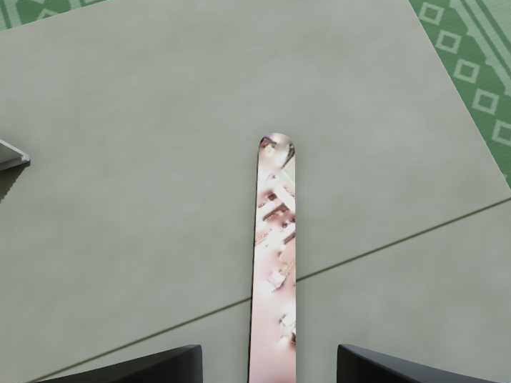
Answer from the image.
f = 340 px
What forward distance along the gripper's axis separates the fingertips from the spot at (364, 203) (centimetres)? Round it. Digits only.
5
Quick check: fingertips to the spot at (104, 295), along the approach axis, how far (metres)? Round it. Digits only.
0.04
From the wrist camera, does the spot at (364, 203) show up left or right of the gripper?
right
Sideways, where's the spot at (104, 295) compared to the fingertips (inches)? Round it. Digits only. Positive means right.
-2
